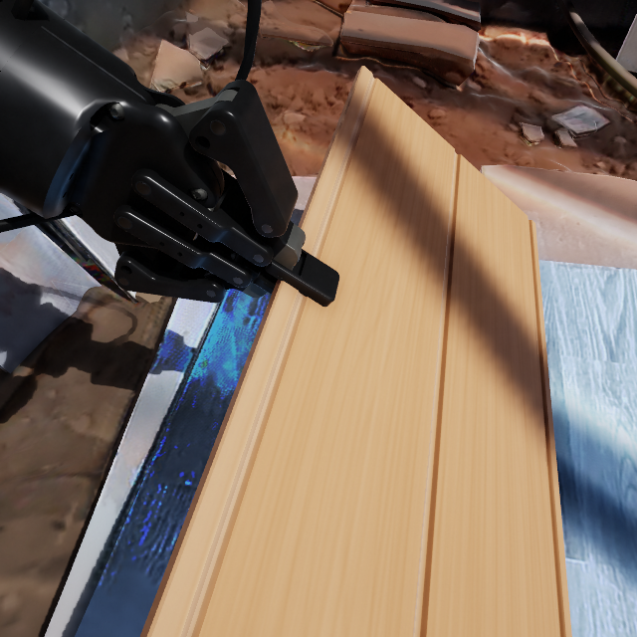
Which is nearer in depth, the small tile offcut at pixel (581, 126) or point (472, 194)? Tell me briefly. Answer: Point (472, 194).
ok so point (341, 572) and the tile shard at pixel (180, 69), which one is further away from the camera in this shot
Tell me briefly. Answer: The tile shard at pixel (180, 69) sits farther back.
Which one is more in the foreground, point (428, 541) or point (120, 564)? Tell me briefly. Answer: Pretty sure it's point (428, 541).
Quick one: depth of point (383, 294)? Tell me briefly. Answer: Somewhere near 0.291 meters.
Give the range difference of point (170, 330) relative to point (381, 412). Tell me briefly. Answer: It's 0.224 meters farther away.
